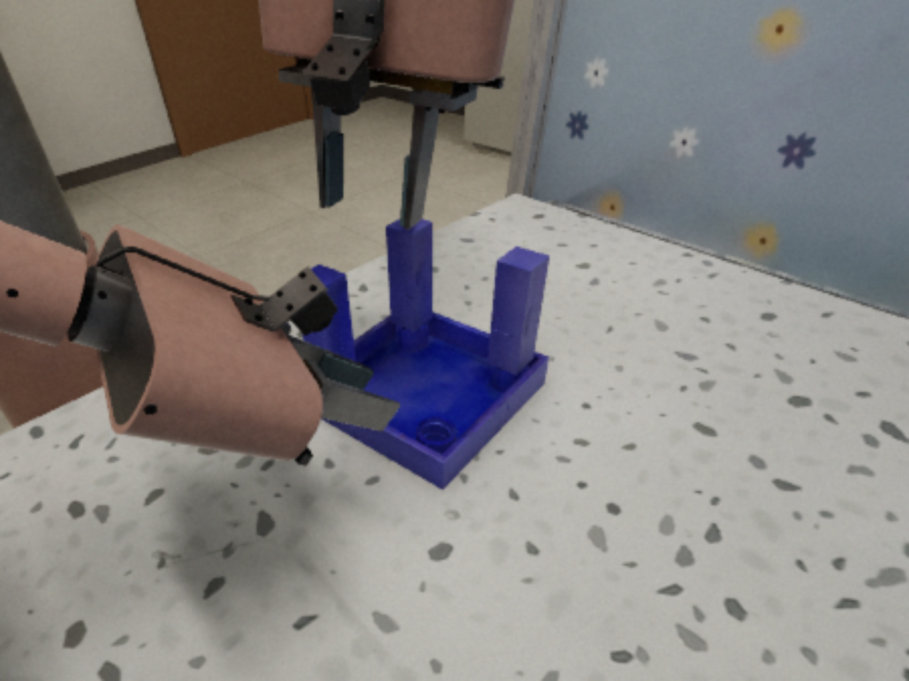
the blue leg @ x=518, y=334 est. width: 4.2 centimeters
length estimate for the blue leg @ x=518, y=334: 10.3 centimeters
